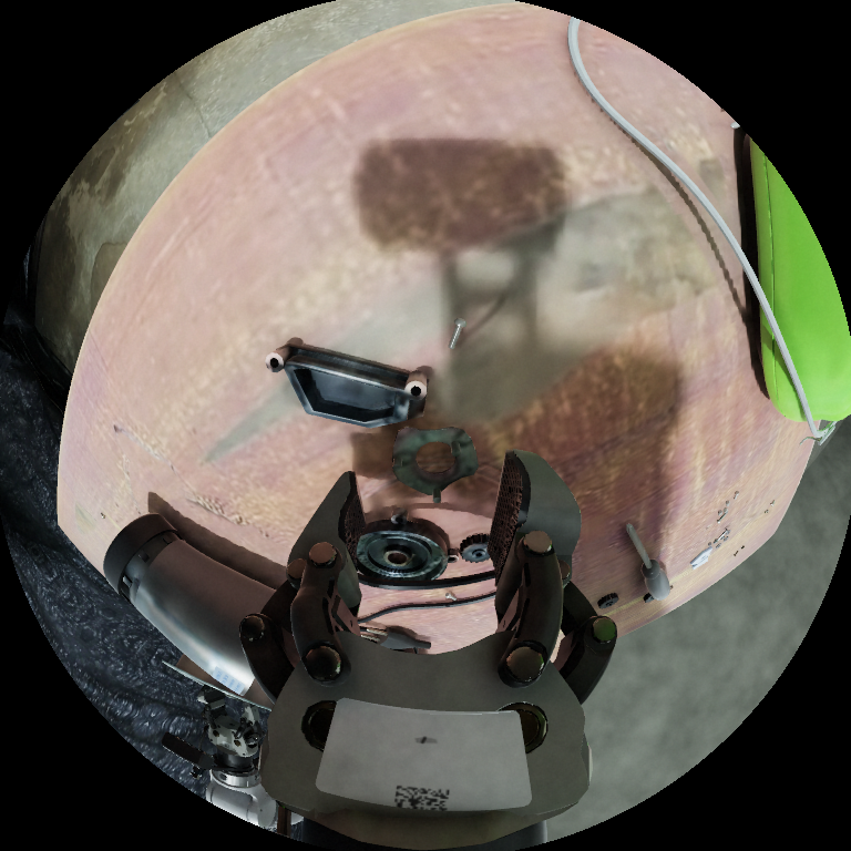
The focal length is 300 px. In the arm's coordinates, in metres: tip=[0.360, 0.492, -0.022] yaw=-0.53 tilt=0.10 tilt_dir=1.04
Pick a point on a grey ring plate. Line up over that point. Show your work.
Grey ring plate: at (460, 467)
Spot straight below the gripper: (428, 462)
Offset right in the picture ≈ 0.014 m
Offset up in the picture ≈ -0.002 m
Picture right, in the arm's axes = (cos(yaw), sin(yaw)) = (cos(-0.53), sin(-0.53)) = (0.863, -0.506)
Picture up, in the arm's axes = (-sin(yaw), cos(yaw)) = (0.506, 0.863)
Move = offset right × picture right + offset up × picture up = 0.014 × (0.863, -0.506) + (-0.002) × (0.506, 0.863) = (0.011, -0.009) m
New position = tip + move = (0.360, 0.492) + (0.011, -0.009) = (0.371, 0.483) m
Length of the move = √(0.011² + (-0.009)²) = 0.014 m
Lined up to begin with (within 0.02 m)? 0.014 < 0.02, so yes
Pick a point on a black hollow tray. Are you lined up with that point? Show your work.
Black hollow tray: at (366, 398)
Spot straight below the gripper: (428, 462)
Offset right in the picture ≈ -0.024 m
Offset up in the picture ≈ 0.035 m
Picture right, in the arm's axes = (cos(yaw), sin(yaw)) = (cos(-0.53), sin(-0.53)) = (0.863, -0.506)
Picture up, in the arm's axes = (-sin(yaw), cos(yaw)) = (0.506, 0.863)
Move = offset right × picture right + offset up × picture up = -0.024 × (0.863, -0.506) + 0.035 × (0.506, 0.863) = (-0.003, 0.042) m
New position = tip + move = (0.360, 0.492) + (-0.003, 0.042) = (0.357, 0.534) m
Length of the move = √((-0.003)² + 0.042²) = 0.042 m
Lined up (within 0.02 m)? 0.042 ≥ 0.02, so no
